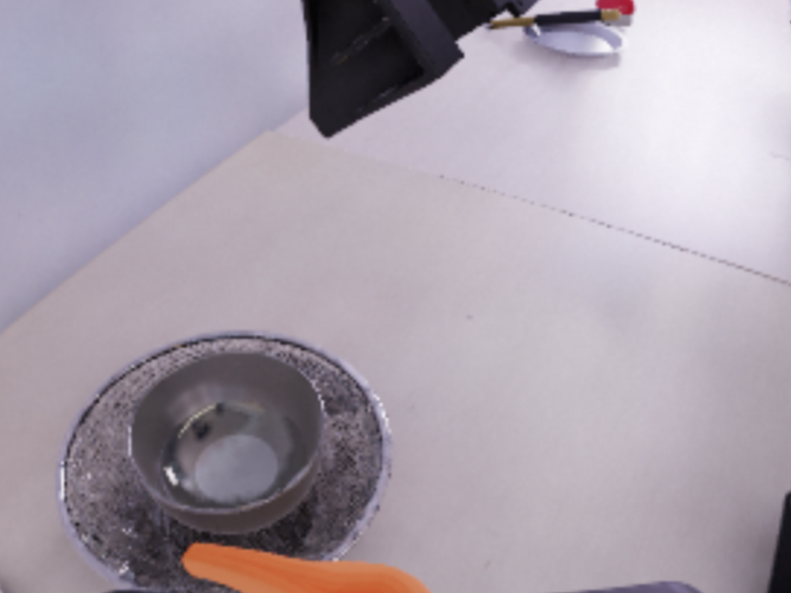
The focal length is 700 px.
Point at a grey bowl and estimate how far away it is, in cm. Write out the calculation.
Position in the image: (243, 430)
Edges: (125, 442), (323, 442)
Apparent size = 323 - 125 = 198 px
True size ≈ 13.4 cm
Distance from the camera = focal length * true size / apparent size = 700 * 13.4 / 198 = 47.4 cm
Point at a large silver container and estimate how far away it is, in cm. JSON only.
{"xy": [342, 398], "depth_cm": 47.9}
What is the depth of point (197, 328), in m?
0.62
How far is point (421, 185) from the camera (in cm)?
80.1
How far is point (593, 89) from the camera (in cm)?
104.1
